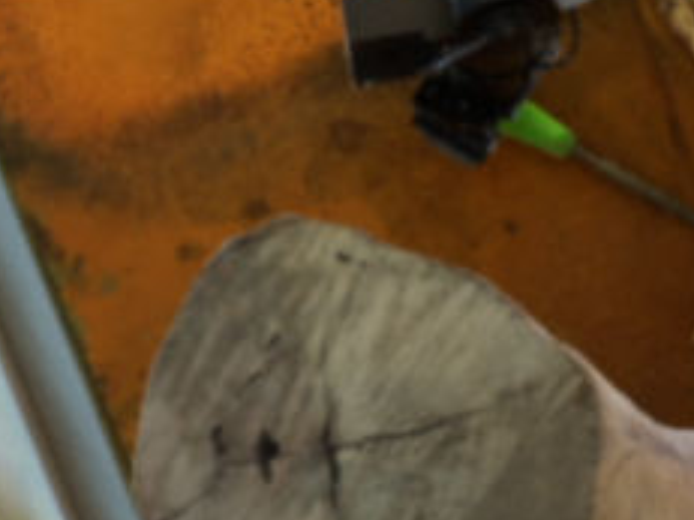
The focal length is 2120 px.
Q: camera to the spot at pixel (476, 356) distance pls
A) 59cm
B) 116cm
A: B
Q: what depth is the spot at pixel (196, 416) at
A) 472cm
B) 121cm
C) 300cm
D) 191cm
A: B
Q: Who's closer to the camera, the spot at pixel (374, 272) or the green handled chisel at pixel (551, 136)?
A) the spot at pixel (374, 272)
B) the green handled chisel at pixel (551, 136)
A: A
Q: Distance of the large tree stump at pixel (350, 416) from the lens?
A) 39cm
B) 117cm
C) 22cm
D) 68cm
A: B
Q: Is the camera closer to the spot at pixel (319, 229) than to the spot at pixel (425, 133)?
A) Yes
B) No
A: A
